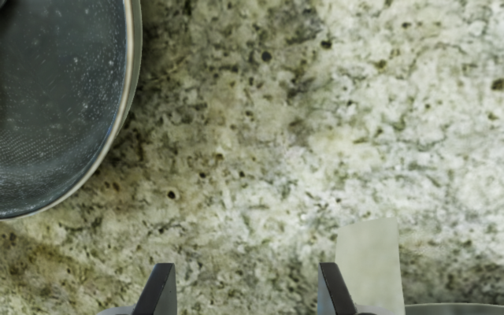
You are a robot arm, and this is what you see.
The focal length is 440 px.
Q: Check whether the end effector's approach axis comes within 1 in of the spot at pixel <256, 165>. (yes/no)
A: yes
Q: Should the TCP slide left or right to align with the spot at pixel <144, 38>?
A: left
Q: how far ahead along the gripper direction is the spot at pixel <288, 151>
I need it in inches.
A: approximately 5.2 in
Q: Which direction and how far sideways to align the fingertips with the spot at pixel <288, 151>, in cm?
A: 2.6 cm right
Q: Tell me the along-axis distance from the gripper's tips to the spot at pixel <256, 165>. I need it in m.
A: approximately 0.137 m
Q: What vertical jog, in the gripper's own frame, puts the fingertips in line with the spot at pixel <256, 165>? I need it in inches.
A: 0.5 in up
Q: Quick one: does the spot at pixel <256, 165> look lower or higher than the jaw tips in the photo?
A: higher
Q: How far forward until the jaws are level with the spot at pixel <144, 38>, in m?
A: approximately 0.147 m
